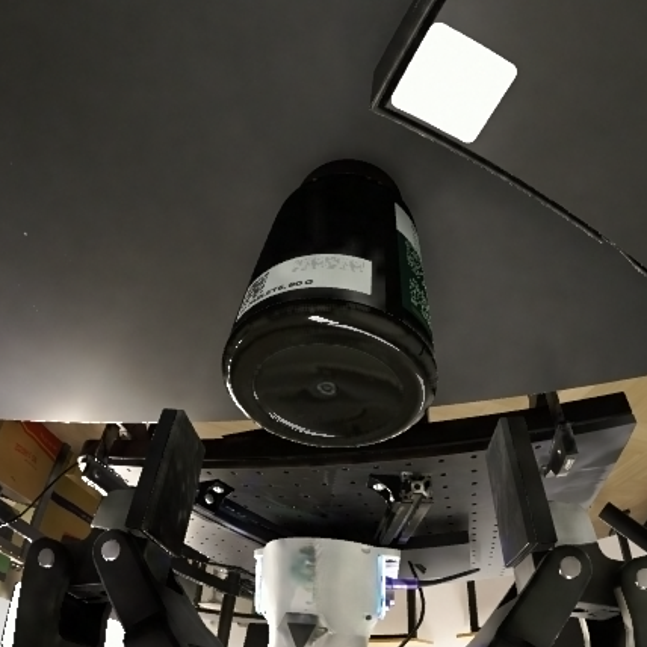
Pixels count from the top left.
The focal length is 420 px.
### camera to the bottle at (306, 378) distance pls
0.117 meters.

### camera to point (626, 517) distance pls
0.419 meters.

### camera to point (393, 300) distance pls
0.107 meters.

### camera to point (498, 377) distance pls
0.278 meters.

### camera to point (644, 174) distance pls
0.095 meters.

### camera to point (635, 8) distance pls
0.063 meters.

